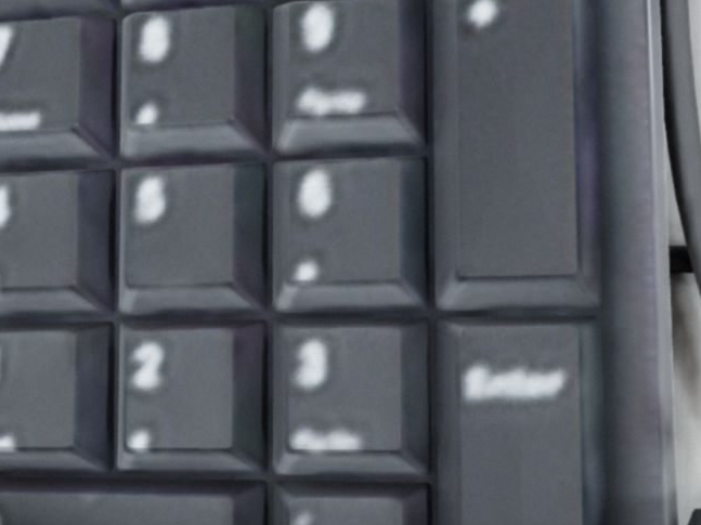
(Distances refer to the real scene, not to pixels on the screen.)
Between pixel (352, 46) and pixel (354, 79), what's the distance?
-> 0.004 metres
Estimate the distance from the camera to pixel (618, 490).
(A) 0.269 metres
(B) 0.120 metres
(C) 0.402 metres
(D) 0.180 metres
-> (B)
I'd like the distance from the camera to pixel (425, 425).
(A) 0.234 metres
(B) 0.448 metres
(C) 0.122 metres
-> (C)
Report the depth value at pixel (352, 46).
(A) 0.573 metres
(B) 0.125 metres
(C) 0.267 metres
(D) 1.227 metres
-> (B)
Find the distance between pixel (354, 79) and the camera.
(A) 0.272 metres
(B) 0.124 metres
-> (B)
